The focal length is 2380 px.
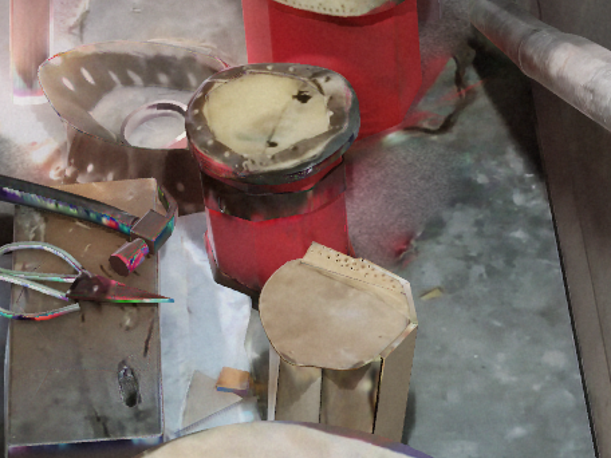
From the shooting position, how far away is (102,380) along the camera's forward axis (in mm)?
2632

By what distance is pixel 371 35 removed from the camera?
2.892 meters

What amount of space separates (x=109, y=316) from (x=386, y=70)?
0.506 metres

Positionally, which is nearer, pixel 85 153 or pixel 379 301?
pixel 379 301

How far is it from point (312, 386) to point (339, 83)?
1.367 feet

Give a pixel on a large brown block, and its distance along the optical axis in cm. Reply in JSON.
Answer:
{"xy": [64, 429], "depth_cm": 258.7}

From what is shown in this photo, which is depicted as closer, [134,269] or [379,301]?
[379,301]

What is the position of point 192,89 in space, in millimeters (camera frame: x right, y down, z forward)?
(-147, -182, 3099)

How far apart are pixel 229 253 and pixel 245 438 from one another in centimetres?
85.9

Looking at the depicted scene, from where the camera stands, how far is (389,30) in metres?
2.901

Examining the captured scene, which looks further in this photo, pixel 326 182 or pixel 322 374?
pixel 326 182

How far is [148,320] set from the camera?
8.827 ft

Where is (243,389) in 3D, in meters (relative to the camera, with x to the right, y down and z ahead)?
(-0.071, 0.182, 2.716)

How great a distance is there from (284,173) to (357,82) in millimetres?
323

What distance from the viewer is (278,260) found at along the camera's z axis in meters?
2.773

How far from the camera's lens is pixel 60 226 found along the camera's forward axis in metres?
2.807

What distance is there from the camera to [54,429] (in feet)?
8.492

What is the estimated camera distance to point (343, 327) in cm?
250.3

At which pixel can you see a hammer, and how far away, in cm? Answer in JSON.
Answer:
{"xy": [125, 259], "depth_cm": 272.1}

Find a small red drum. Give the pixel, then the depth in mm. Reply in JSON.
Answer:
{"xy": [287, 134], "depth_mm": 2698}
